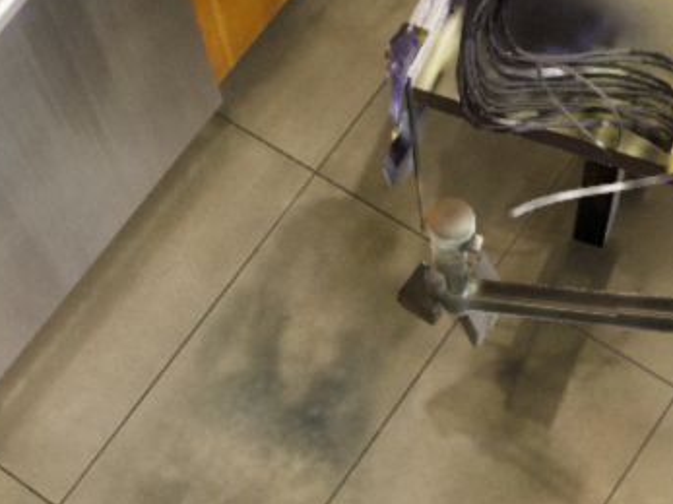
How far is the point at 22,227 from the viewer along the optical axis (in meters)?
1.963

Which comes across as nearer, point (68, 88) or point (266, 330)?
point (68, 88)

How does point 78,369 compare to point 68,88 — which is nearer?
point 68,88

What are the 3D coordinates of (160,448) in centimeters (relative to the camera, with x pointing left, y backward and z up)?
(24.0, -219.4, -26.7)

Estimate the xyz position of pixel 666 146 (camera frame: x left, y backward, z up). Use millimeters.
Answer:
(-292, -1439, 94)

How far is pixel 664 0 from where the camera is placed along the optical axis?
1.512 m

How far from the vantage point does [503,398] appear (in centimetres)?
218.1

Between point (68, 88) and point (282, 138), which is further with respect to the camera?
point (282, 138)

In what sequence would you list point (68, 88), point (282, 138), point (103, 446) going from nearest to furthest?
point (68, 88) < point (103, 446) < point (282, 138)

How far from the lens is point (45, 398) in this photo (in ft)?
7.346

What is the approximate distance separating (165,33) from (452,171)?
0.515 meters

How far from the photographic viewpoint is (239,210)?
91.78 inches

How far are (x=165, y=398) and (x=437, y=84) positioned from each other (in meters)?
0.875

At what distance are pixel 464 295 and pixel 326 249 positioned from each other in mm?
1227

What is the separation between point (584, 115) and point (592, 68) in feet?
0.163

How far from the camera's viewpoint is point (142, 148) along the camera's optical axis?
6.983 feet

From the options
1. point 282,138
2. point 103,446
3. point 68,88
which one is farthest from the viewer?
point 282,138

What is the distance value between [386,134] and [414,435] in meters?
0.458

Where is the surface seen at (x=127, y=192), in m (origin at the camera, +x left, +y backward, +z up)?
(0.281, -2.158, 0.079)

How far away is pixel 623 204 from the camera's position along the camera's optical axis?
228.1cm

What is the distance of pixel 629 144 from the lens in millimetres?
1451

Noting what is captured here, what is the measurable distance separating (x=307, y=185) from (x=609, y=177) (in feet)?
1.563

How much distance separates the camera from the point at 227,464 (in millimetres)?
2177
